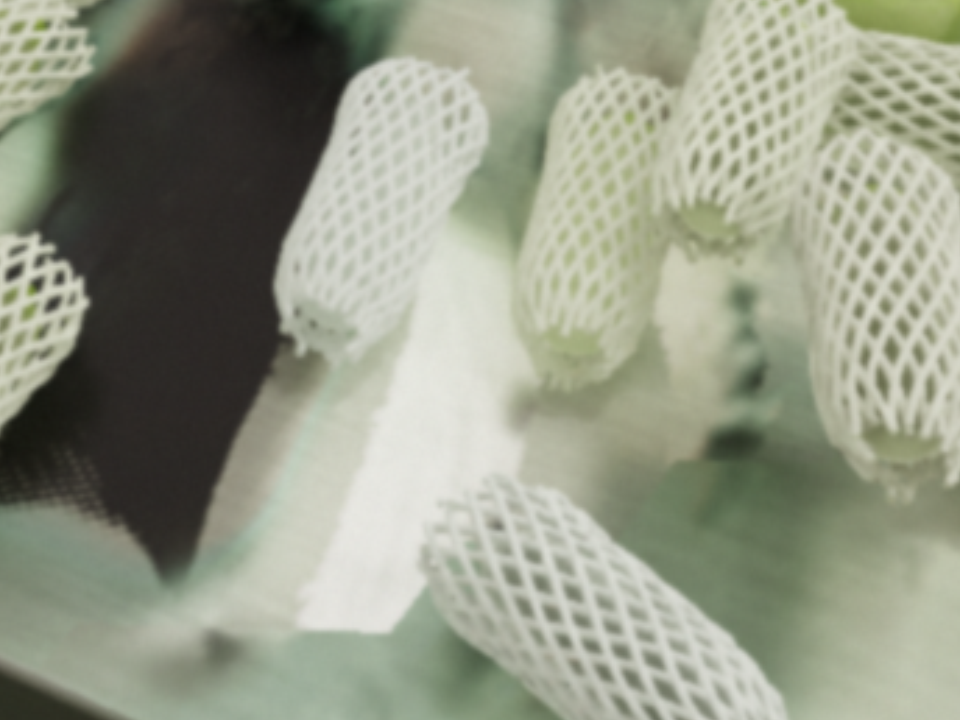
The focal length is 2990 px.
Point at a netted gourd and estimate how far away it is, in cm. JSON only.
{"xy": [757, 76], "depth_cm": 170.6}
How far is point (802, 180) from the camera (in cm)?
158.6
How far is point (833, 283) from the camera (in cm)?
153.0
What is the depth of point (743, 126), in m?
1.653
